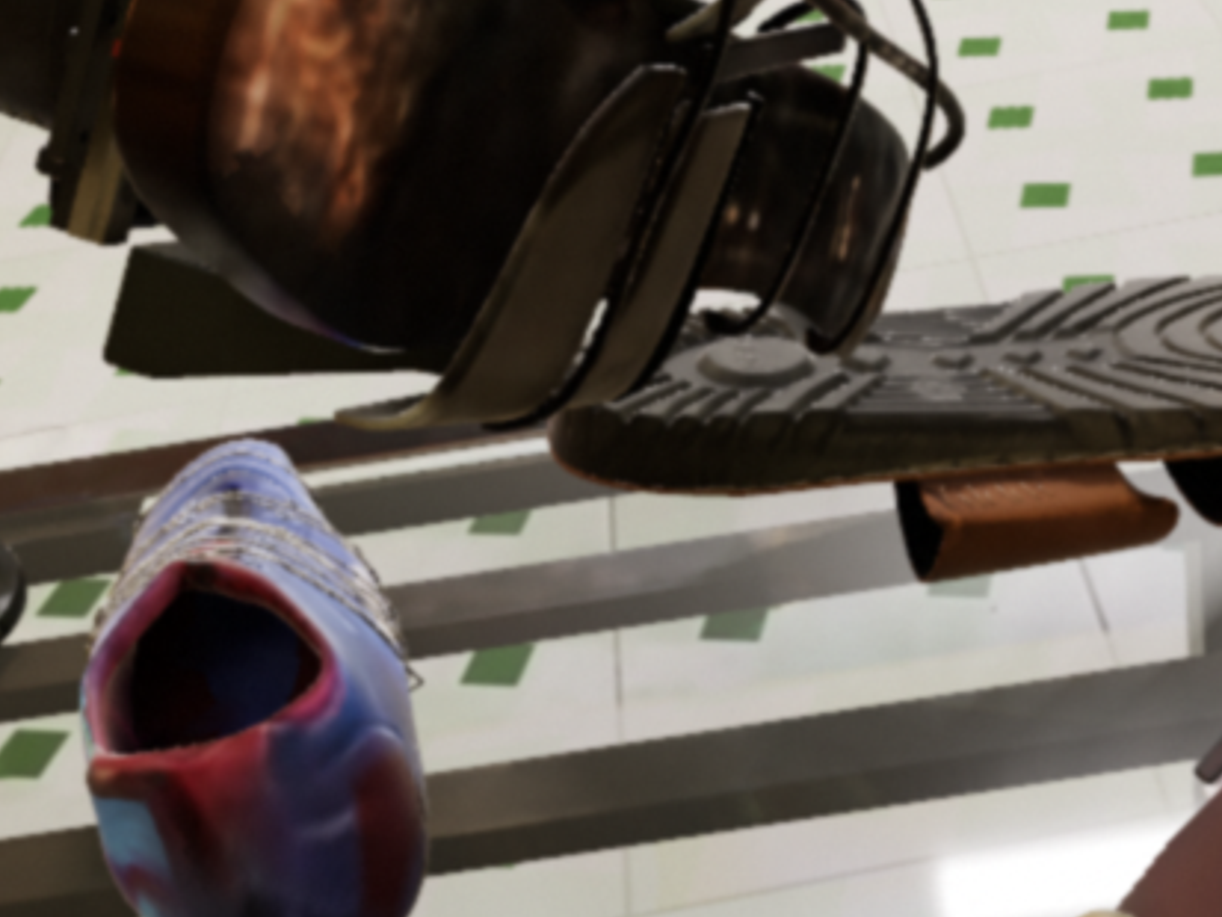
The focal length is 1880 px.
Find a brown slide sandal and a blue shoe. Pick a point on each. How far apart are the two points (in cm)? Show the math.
Brown slide sandal: pixel (755, 409), depth ≈ 49.6 cm
Blue shoe: pixel (205, 613), depth ≈ 55.8 cm
Gap in the image plane ≈ 17.8 cm
Depth gap = 55.8 - 49.6 = 6.2 cm
Total distance = √(gap in the image plane² + depth gap²) = √(17.8² + 6.2²) = 18.8 cm
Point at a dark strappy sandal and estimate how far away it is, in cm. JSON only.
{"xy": [400, 63], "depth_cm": 24.0}
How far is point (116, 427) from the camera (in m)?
1.469
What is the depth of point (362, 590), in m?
0.532
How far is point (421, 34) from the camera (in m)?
0.242
